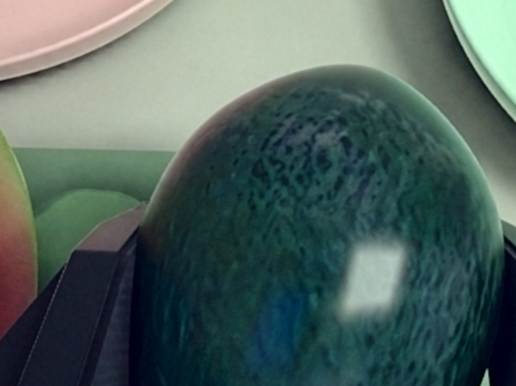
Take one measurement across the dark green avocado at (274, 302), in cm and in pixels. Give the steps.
Actual size ≈ 5.0 cm
Endpoints: (131, 296), (500, 313)
Apparent size = √((500 - 131)² + (313 - 296)²) = 369 px
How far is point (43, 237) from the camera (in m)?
0.18
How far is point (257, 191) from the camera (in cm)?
8.7
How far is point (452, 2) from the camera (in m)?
0.19
